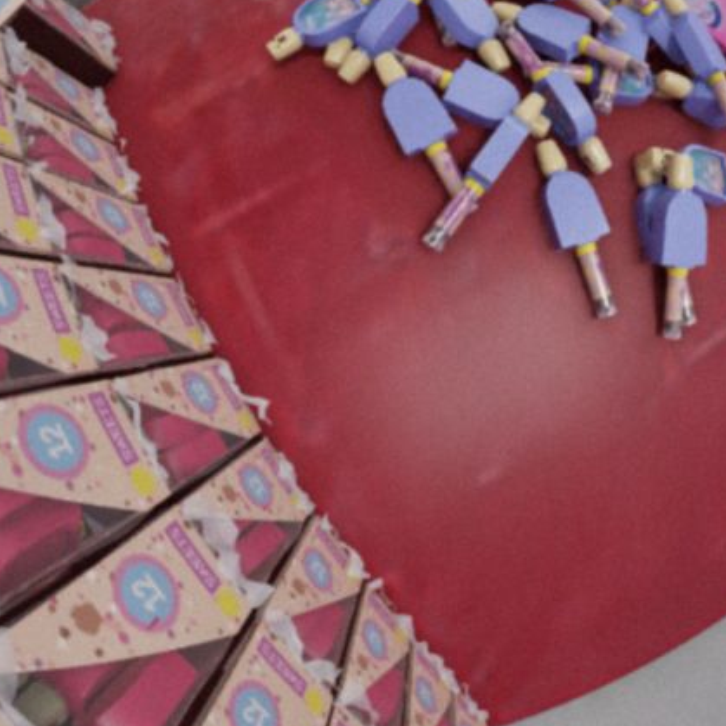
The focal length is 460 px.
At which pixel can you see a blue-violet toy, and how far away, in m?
[555,23], 0.358 m

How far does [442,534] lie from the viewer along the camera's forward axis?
1.581ft

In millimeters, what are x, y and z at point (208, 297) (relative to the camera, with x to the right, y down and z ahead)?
(-170, -70, 488)

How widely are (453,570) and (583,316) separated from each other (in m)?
0.314

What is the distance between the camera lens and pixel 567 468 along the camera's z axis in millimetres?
457

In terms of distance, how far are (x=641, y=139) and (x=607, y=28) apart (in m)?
0.132

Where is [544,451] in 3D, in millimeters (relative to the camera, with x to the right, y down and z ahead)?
(190, 97, 458)

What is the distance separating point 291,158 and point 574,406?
0.400m

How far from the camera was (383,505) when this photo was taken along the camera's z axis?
48.7 centimetres

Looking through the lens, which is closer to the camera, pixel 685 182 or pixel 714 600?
pixel 685 182

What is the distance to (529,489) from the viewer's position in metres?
0.464

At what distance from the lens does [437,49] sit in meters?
0.425

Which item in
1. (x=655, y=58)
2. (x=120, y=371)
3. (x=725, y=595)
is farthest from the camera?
(x=725, y=595)

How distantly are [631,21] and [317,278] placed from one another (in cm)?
45.5

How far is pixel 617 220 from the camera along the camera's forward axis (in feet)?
1.382

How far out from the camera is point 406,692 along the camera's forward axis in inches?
16.06

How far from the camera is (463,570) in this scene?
484 mm

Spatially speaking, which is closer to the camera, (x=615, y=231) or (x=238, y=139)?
(x=615, y=231)
